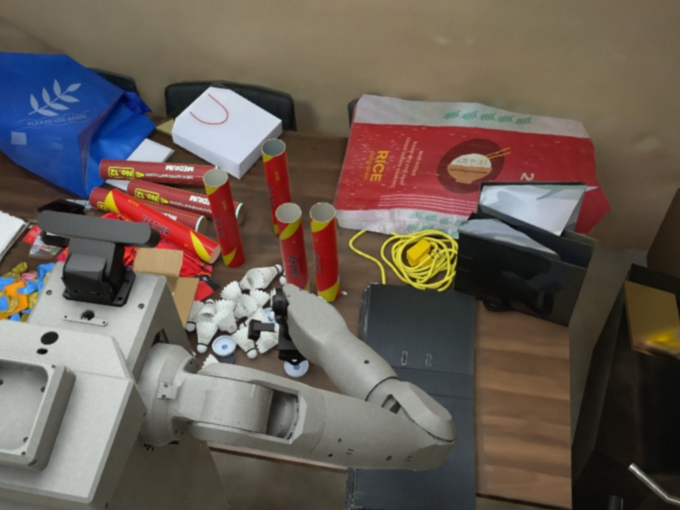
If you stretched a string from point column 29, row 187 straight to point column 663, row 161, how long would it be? Taking depth into account, point column 29, row 187 and point column 663, row 161 are 2.02 meters apart.
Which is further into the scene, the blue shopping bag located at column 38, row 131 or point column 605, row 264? Of the blue shopping bag located at column 38, row 131 and point column 605, row 264, the more remote from the camera is point column 605, row 264.
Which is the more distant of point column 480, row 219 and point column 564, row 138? Between point column 564, row 138 and point column 480, row 219, the one that lies farther from the camera is point column 564, row 138.
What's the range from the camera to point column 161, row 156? Point column 161, row 156 is at a depth of 2.40 meters.
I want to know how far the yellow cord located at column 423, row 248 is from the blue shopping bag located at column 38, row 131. Measured point to point, the yellow cord located at column 423, row 248 and the blue shopping bag located at column 38, row 131 are 1.10 meters apart.
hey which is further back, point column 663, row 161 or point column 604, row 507 Comparing point column 604, row 507 and point column 663, row 161, the more distant object is point column 663, row 161.
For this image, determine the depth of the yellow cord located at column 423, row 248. The distance between the lens and the yellow cord located at column 423, row 248 is 2.15 meters.
